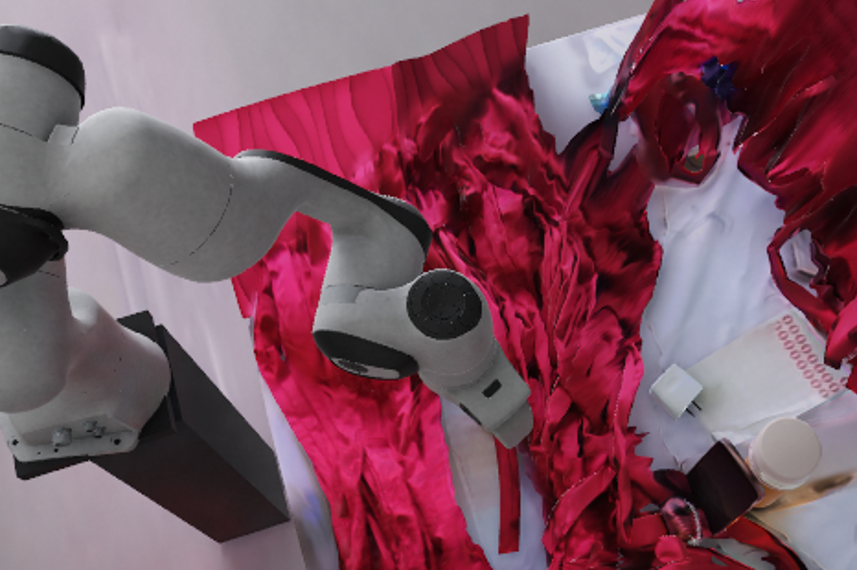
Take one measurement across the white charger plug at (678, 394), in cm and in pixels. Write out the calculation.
Actual span ≈ 5.6 cm
Opposite edges: (663, 410), (695, 378)
Apparent span = sqrt((695 - 663)^2 + (410 - 378)^2) = 45 px
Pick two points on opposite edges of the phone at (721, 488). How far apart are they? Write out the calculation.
Actual span ≈ 8.0 cm
Opposite edges: (700, 458), (741, 516)
Apparent span = sqrt((741 - 700)^2 + (516 - 458)^2) = 71 px
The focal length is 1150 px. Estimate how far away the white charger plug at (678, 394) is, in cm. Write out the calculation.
Distance = focal length * actual span / apparent span = 1150 * 5.6 / 45 = 143.1 cm
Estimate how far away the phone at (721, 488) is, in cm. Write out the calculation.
Distance = focal length * actual span / apparent span = 1150 * 8.0 / 71 = 129.6 cm
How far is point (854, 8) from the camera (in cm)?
166.3
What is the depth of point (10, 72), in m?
0.90
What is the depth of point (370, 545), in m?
1.40
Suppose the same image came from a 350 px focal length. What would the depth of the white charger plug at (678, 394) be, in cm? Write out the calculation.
Distance = focal length * actual span / apparent span = 350 * 5.6 / 45 = 43.6 cm
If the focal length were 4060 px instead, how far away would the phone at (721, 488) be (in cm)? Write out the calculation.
Distance = focal length * actual span / apparent span = 4060 * 8.0 / 71 = 457.5 cm
